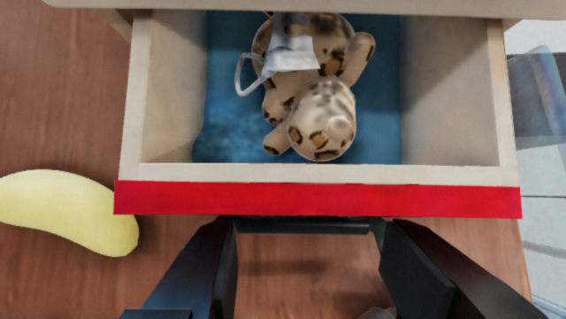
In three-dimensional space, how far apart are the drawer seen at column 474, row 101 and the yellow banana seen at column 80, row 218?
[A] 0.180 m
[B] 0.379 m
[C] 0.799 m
[A]
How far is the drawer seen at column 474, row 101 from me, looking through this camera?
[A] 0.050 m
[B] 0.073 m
[B]
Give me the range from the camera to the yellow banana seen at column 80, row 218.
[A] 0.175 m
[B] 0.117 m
[B]
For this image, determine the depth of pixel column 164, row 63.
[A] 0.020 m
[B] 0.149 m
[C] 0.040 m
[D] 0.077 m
[D]
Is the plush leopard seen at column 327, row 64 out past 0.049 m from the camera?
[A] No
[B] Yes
[B]
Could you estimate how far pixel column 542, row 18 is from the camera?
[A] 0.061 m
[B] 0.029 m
[A]
